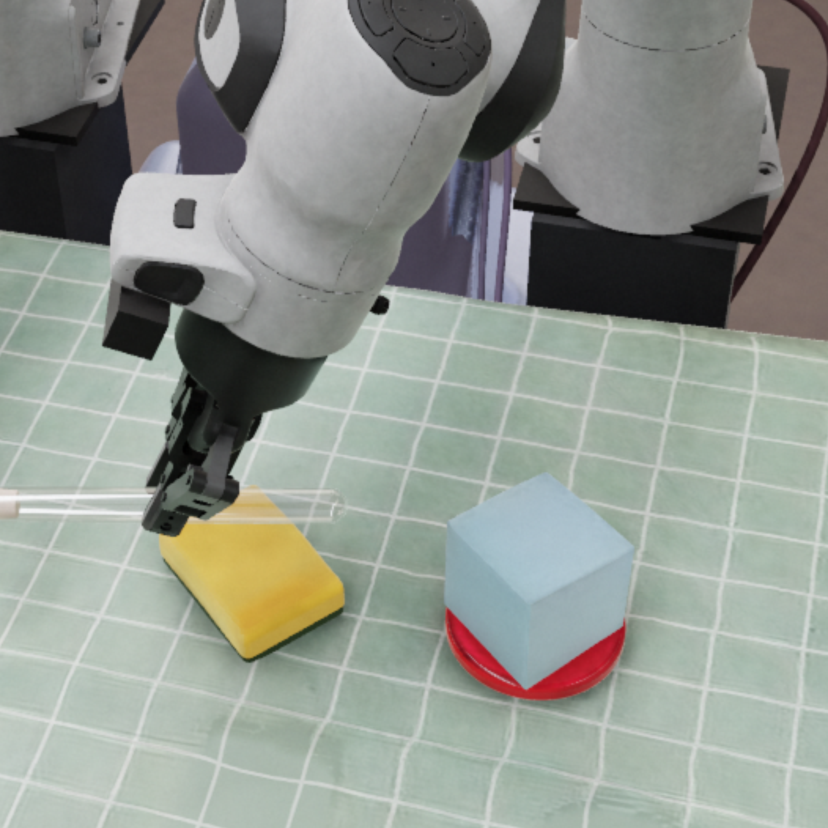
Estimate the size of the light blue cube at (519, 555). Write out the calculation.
True size ~ 10.0 cm
Edge pixels: (475, 507), (599, 640)
Size in pixels = sqrt((599 - 475)**2 + (640 - 507)**2) = 182 px
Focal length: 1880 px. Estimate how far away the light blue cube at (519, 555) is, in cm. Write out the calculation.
Distance = focal length * true size / size in pixels = 1880 * 10.0 / 182 = 103.3 cm
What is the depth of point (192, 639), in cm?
105.1
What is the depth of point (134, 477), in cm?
115.0
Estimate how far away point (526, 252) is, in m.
1.833
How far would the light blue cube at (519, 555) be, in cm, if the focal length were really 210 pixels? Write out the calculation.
Distance = focal length * true size / size in pixels = 210 * 10.0 / 182 = 11.5 cm
